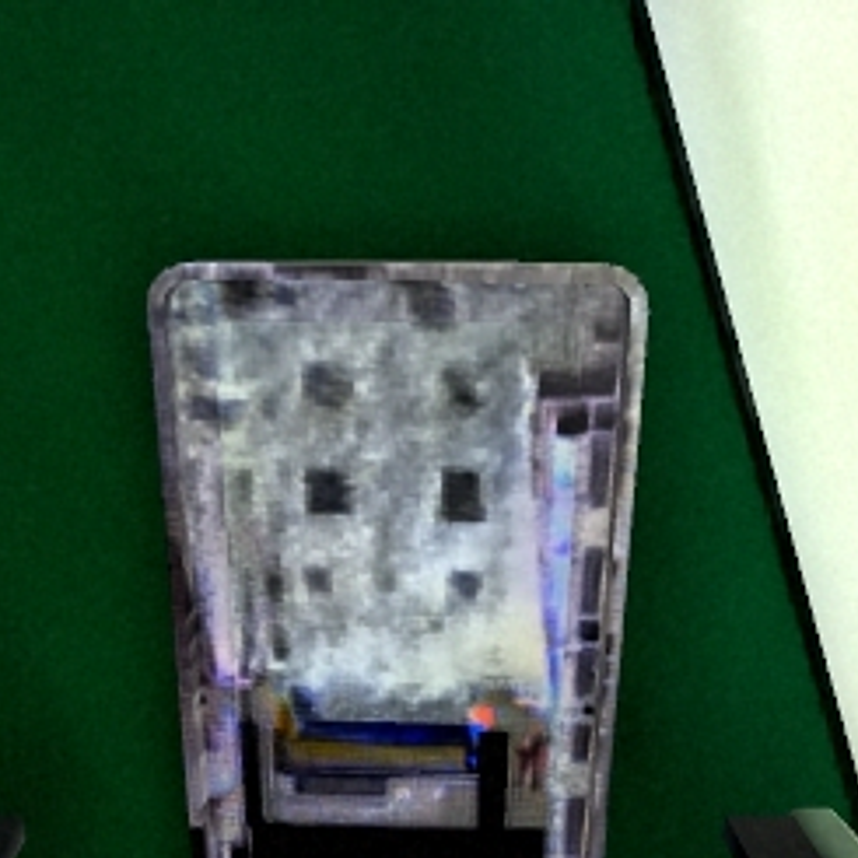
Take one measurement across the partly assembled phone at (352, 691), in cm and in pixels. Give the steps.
Real size ≈ 5.7 cm
Edge pixels: (178, 691), (616, 691)
Size in the image = 616 - 178 = 438 px
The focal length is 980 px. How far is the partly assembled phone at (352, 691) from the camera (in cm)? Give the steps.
Depth = focal length × real size / size in the image = 980 × 5.7 / 438 = 12.8 cm
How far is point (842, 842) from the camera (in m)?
0.101
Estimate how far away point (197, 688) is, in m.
0.131
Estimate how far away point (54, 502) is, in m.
0.133
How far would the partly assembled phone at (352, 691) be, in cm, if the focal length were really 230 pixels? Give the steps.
Depth = focal length × real size / size in the image = 230 × 5.7 / 438 = 3.0 cm
